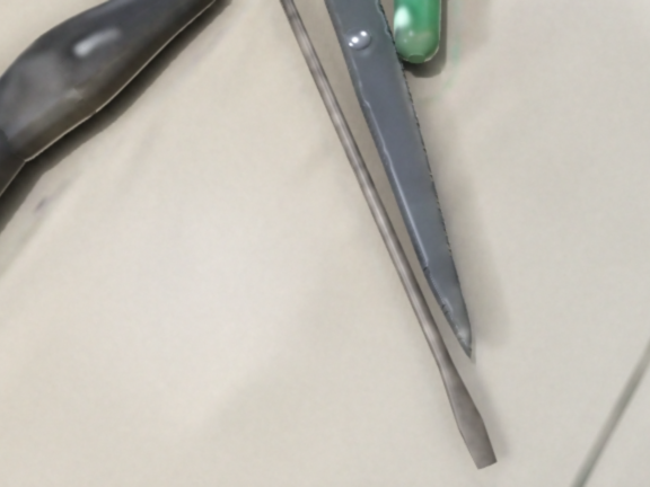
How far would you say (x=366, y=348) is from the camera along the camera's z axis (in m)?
0.107

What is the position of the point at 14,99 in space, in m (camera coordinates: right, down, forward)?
(-0.069, -0.032, 0.113)

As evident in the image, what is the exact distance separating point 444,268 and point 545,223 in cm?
2.6

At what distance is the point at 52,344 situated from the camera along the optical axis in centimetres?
11.0

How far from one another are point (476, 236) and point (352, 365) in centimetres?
3.8

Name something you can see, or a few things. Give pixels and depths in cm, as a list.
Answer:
- black pliers (111, 34): 11.6 cm
- thin metal rod (473, 442): 9.9 cm

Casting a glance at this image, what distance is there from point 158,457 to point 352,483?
0.039m

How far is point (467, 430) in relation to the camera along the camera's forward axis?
0.325ft

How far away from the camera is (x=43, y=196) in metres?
0.119

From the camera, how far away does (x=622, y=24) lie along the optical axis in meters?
0.120

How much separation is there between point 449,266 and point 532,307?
2.0 centimetres

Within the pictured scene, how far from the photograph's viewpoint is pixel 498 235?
0.110 meters

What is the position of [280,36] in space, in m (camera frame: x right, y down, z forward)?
(-0.011, -0.050, 0.125)

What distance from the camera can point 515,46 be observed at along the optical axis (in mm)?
120

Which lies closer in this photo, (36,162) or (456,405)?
(456,405)

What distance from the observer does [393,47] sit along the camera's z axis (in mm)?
115
